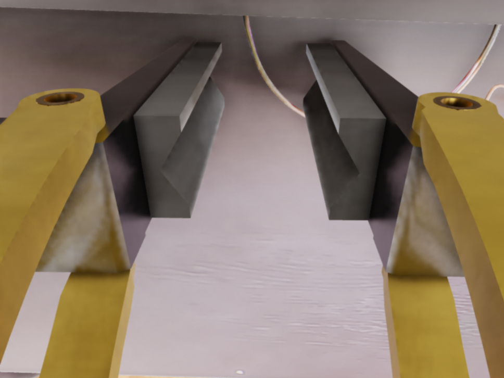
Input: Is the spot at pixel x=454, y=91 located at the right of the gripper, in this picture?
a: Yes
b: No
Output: a: Yes
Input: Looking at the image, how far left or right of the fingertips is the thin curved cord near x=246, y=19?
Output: 0.6 cm to the left
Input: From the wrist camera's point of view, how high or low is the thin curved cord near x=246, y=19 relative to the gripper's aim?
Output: 1.6 cm up
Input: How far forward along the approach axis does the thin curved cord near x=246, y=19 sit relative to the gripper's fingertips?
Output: 0.9 cm
